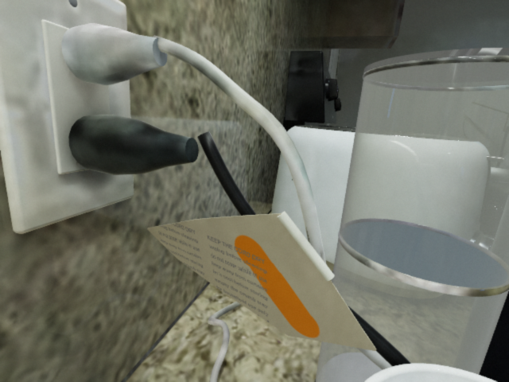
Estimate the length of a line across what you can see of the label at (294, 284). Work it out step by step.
Physical size ≈ 9.5 cm
Edges: (204, 218), (370, 339)
Apparent size = √((370 - 204)² + (339 - 218)²) = 205 px
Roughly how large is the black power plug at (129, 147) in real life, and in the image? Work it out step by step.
Physical size ≈ 6.2 cm
Edges: (69, 135), (194, 160)
Apparent size = √((194 - 69)² + (160 - 135)²) = 127 px
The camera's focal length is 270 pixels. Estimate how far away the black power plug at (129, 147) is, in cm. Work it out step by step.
Depth = focal length × physical size / apparent size = 270 × 6.2 / 127 = 13.2 cm
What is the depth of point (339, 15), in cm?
122.4
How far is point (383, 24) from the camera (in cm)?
118.0
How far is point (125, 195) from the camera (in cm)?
17.7
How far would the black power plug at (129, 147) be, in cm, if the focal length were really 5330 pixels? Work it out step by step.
Depth = focal length × physical size / apparent size = 5330 × 6.2 / 127 = 260.2 cm
